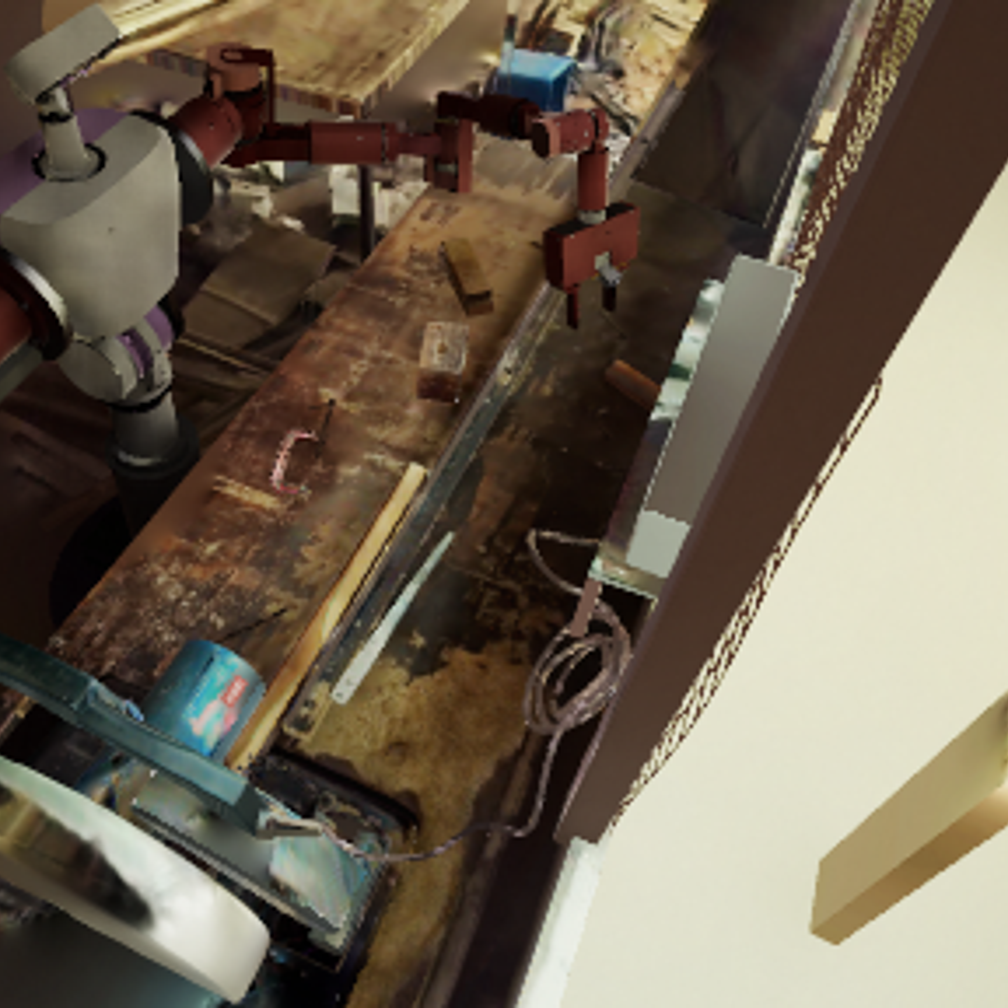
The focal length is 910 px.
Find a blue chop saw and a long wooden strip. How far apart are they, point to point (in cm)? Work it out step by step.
Blue chop saw: at (124, 782), depth ≈ 85.7 cm
Long wooden strip: at (260, 736), depth ≈ 107.5 cm
Gap across the image ≈ 8.4 cm
Depth gap = 107.5 - 85.7 = 21.8 cm
Total distance = √(gap across the image² + depth gap²) = √(8.4² + 21.8²) = 23.4 cm
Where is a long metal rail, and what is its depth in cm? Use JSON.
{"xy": [337, 659], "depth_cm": 119.7}
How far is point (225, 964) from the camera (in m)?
0.769
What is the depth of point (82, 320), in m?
1.219
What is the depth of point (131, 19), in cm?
233.2
